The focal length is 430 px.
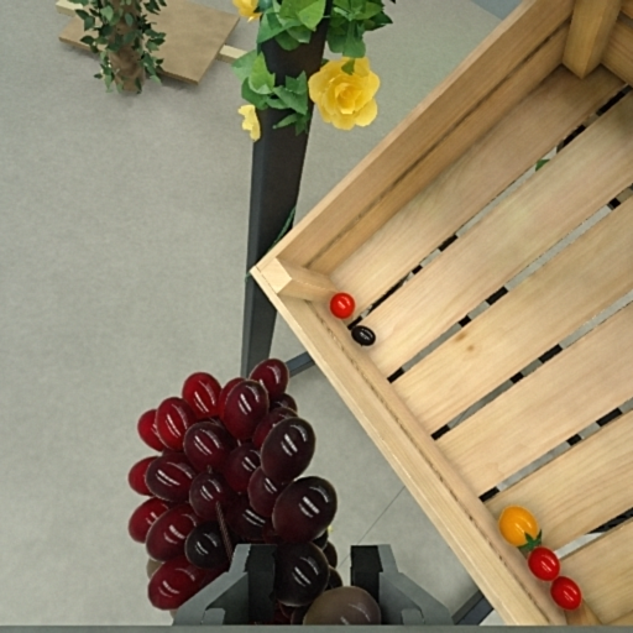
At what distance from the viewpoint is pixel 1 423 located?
0.67 meters

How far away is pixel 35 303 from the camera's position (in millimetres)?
776

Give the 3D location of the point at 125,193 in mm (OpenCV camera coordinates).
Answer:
(-418, -269, 944)

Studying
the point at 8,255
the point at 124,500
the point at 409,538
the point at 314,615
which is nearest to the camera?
the point at 314,615

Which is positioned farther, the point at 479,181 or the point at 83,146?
the point at 83,146

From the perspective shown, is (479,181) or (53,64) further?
(53,64)

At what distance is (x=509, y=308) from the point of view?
431mm

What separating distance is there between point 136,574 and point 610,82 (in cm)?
80.6

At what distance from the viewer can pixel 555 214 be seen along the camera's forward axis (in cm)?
41.9

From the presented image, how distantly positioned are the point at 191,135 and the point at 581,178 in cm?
93.1

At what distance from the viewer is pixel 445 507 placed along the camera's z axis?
345 mm

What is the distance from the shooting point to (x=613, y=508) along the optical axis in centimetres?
39.0

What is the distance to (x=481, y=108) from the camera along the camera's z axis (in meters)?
0.40

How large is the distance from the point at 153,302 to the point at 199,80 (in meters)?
0.68

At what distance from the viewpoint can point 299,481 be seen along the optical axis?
15.7cm

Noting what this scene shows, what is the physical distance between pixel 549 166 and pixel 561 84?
0.08 metres

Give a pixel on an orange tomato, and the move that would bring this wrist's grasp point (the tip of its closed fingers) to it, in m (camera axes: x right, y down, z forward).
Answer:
(512, 521), offset (0.179, 0.095, 0.231)

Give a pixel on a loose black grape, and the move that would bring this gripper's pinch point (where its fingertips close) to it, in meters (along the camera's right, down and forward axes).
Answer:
(357, 335), offset (0.046, -0.070, 0.308)

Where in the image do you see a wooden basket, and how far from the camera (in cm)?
(505,121), 44.1 cm

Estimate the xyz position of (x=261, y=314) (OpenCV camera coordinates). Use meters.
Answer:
(-0.066, -0.002, 0.515)
